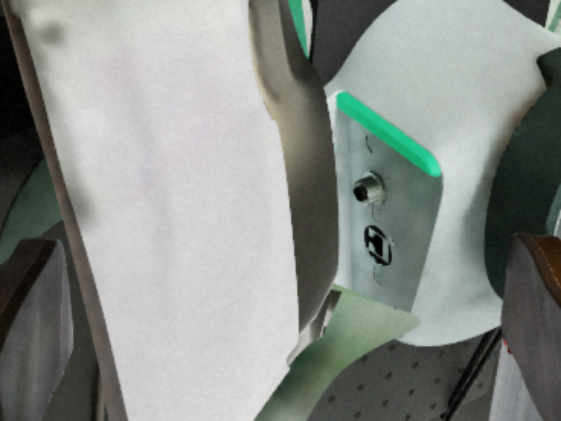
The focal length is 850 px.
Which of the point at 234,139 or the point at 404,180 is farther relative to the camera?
the point at 404,180

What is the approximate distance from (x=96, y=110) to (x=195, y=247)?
43mm

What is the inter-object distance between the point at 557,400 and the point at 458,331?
0.339 m

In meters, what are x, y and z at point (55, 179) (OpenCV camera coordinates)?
(-0.047, -0.007, 0.178)

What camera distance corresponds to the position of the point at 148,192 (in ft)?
0.604

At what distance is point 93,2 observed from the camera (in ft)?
0.586

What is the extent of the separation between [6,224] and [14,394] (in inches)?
10.11

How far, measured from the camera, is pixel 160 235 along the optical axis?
0.190 metres

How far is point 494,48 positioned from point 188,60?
0.245m

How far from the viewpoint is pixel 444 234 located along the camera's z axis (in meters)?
0.405

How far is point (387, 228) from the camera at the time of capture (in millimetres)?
440

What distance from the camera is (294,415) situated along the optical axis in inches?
11.80

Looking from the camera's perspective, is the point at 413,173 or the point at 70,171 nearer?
the point at 70,171

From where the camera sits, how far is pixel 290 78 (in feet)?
0.727

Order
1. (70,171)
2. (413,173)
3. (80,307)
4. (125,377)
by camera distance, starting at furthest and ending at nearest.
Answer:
(80,307)
(413,173)
(125,377)
(70,171)

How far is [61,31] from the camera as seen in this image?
0.172 m

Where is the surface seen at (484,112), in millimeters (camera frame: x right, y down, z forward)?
(92, -45, 382)
